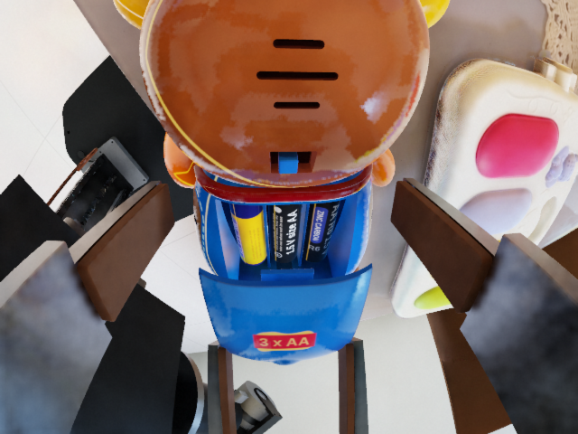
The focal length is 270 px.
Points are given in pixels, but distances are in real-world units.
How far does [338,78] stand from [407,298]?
9.70 inches

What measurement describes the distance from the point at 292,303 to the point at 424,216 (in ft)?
0.142

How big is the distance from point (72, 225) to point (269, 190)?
317 mm

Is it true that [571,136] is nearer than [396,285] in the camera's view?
Yes

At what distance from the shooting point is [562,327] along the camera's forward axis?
0.023m

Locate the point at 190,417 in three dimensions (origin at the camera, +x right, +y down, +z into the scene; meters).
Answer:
(-0.143, 0.290, 0.297)

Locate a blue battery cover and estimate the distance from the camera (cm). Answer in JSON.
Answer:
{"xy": [284, 332], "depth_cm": 7.9}

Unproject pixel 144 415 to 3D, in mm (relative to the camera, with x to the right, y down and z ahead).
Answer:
(-183, 252, 242)

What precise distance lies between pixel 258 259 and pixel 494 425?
548 millimetres

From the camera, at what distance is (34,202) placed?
0.208m

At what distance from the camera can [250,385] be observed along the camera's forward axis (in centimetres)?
52.8

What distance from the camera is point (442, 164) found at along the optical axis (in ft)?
0.474

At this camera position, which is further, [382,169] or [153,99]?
[382,169]

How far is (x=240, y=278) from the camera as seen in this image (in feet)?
0.444

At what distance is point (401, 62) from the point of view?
0.166 ft

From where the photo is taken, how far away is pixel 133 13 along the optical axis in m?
0.061

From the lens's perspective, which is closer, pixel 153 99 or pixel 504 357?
pixel 504 357

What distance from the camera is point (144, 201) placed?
6.7cm
